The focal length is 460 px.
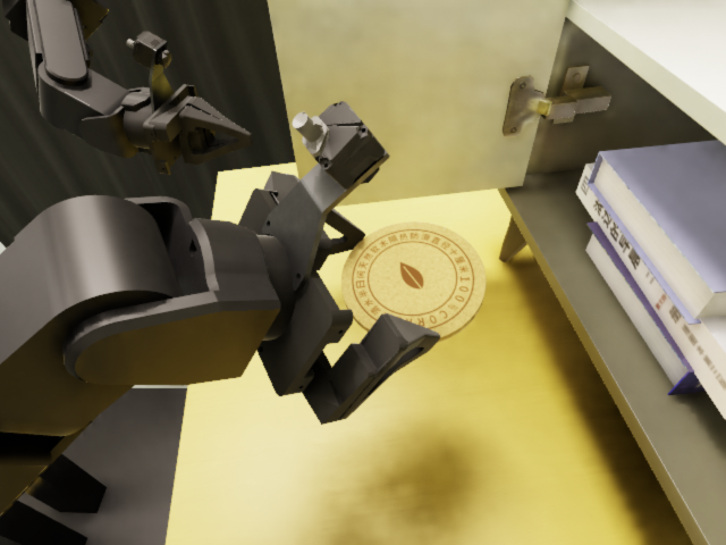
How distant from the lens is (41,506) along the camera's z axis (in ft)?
3.004

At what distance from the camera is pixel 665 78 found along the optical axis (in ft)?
1.006

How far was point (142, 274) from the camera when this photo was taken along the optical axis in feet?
0.567

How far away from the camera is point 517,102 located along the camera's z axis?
0.461 metres

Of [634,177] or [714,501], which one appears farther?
[634,177]

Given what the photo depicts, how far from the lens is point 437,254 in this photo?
329 millimetres

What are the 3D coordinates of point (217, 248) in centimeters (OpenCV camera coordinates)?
(-6.4, -1.1, 19.8)

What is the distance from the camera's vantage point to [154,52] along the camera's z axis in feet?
1.518

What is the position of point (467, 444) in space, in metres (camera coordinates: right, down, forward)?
(0.107, 0.176, 0.477)

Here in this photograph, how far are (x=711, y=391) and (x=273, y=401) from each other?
1.297 feet

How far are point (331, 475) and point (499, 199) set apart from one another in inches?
19.41

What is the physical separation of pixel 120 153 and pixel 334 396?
45.9 cm

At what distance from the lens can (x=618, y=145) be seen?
550mm

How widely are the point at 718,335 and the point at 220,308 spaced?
12.80 inches

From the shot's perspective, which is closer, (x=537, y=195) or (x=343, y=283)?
(x=343, y=283)

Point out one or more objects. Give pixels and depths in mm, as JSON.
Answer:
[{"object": "dark blue book", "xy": [668, 355], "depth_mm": 371}]

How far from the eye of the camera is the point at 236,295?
7.51 inches

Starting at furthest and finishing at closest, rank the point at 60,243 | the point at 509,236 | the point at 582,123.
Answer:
the point at 509,236 → the point at 582,123 → the point at 60,243
